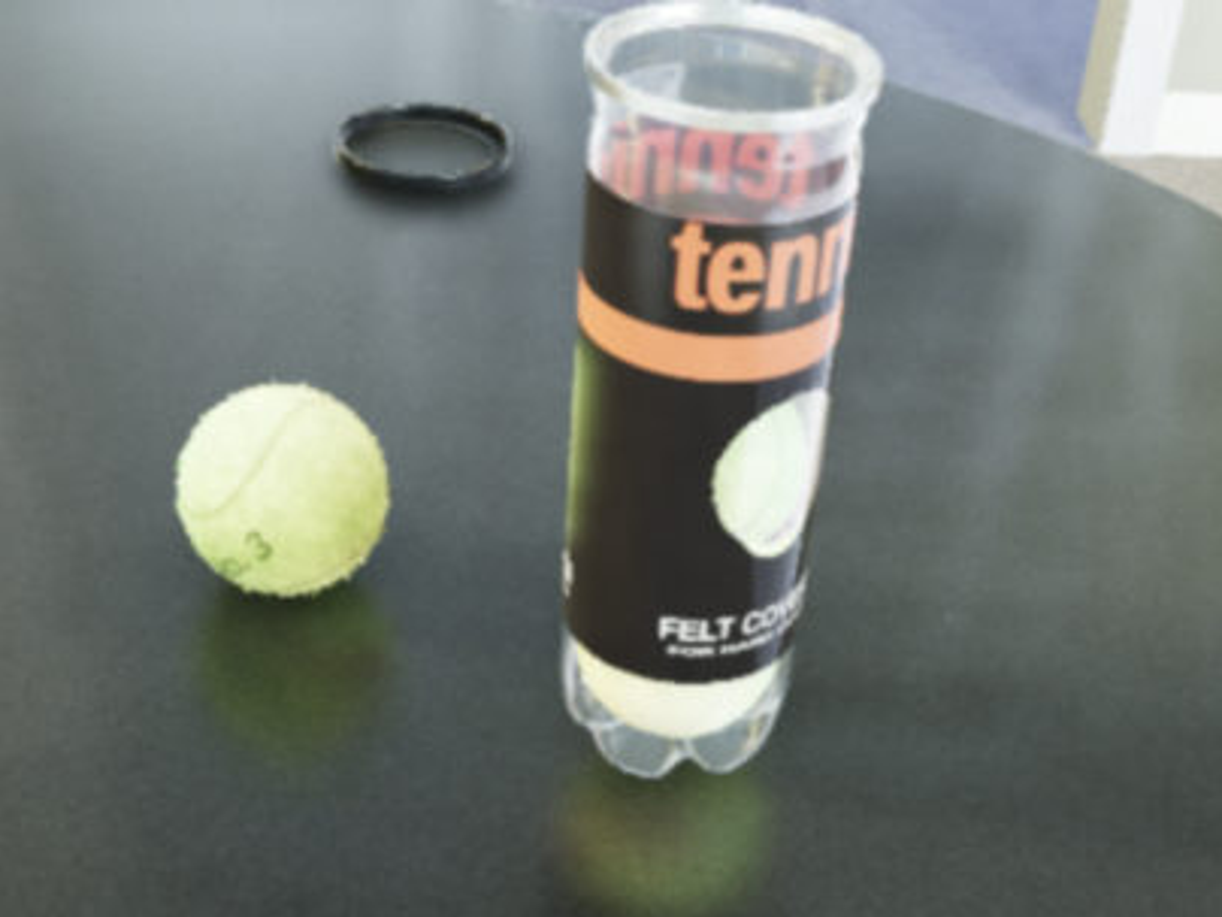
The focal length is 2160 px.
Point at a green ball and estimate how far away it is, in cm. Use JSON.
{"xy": [294, 470], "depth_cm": 68.1}
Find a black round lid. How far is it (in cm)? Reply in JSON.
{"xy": [482, 155], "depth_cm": 100.3}
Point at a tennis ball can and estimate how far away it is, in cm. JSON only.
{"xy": [663, 258], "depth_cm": 54.6}
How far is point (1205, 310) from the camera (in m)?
0.931
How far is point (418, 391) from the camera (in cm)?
83.5
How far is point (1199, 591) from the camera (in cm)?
76.1
